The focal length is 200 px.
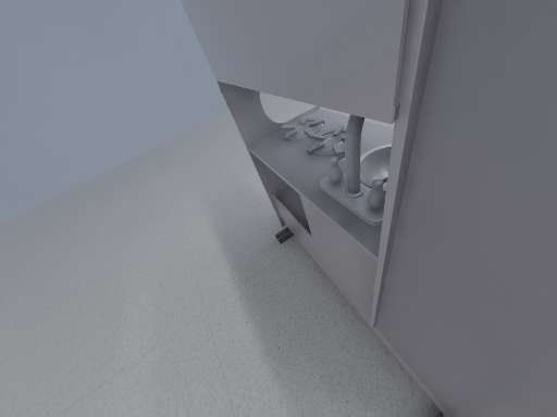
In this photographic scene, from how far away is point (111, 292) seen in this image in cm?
105.0

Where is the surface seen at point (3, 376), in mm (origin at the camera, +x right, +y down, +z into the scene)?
(-1247, 763, 890)

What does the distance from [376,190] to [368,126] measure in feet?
1.050

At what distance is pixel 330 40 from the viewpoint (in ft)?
0.493

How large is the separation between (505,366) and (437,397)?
0.336 meters

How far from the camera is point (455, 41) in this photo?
0.103m

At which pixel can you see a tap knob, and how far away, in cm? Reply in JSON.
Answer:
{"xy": [378, 201], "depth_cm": 31.1}

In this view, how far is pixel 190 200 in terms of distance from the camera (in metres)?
1.455

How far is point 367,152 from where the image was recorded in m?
0.457

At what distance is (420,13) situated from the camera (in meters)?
0.101

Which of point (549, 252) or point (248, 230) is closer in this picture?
point (549, 252)

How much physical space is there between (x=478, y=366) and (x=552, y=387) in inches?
3.25

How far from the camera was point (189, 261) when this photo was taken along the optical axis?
104.2 cm

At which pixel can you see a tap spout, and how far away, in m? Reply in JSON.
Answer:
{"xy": [356, 126], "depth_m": 0.277}

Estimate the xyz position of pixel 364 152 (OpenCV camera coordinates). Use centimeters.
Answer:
(20.4, -13.2, 46.3)

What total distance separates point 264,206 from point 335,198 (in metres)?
0.806

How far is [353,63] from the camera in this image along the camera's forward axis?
5.66 inches

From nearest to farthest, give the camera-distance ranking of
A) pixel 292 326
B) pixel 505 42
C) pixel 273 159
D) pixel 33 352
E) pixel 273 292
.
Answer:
pixel 505 42 < pixel 273 159 < pixel 292 326 < pixel 273 292 < pixel 33 352

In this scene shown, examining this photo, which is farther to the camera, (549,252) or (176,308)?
(176,308)
